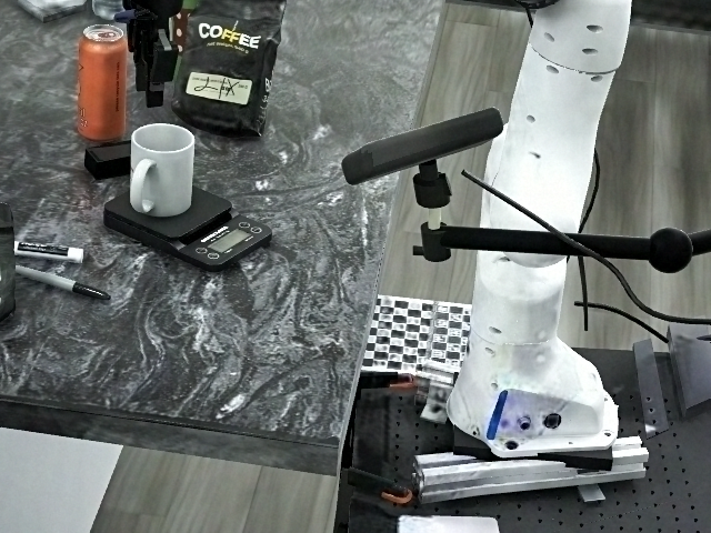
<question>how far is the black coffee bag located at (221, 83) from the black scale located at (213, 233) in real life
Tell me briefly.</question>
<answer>The distance is about 0.32 m.</answer>
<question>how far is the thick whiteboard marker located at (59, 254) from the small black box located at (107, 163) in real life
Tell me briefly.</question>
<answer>The distance is about 0.23 m.</answer>
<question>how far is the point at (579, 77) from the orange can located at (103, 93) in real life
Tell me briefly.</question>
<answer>The distance is about 0.77 m.</answer>
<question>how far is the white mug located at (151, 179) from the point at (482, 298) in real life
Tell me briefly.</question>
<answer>The distance is about 0.45 m.</answer>
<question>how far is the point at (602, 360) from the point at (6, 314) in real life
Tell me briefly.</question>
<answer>The distance is about 0.90 m.</answer>
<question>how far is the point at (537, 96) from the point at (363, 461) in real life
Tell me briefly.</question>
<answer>The distance is about 0.57 m.</answer>
